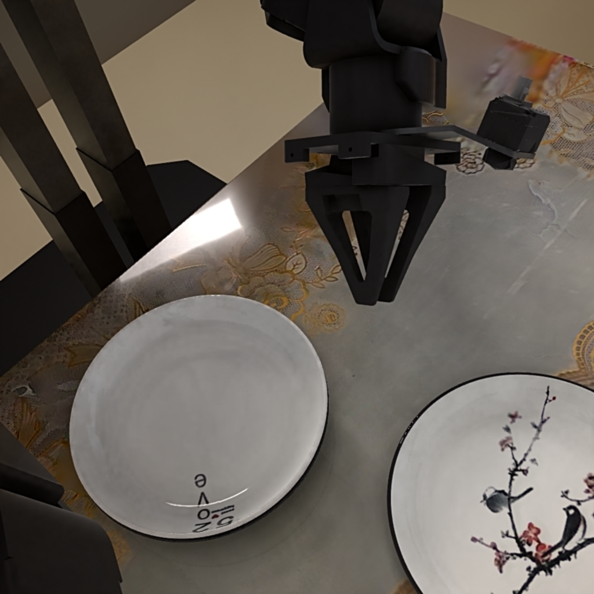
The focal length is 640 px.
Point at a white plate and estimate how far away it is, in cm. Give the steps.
Location: (167, 415)
Edges: (103, 510), (292, 321)
Span in pixels = √((292 - 103)² + (510 - 321)²) = 267 px
True span ≈ 18.1 cm
Distance from the camera = focal length · true span / span in pixels = 640 · 18.1 / 267 = 43.4 cm
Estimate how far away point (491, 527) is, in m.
0.41
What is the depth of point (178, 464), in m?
0.45
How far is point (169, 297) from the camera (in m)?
0.55
